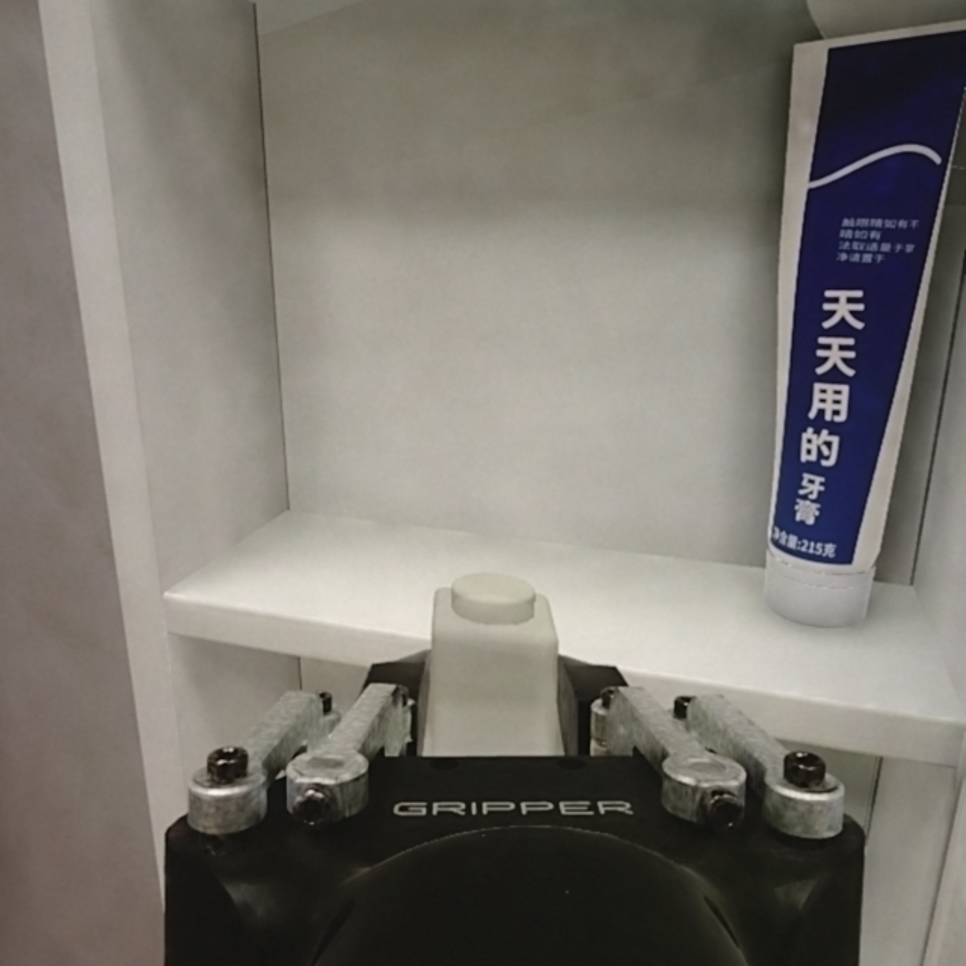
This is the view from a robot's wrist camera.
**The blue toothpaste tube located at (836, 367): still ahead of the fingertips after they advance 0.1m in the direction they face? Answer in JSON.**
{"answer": false}

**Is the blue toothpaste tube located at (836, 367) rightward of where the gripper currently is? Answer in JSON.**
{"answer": true}

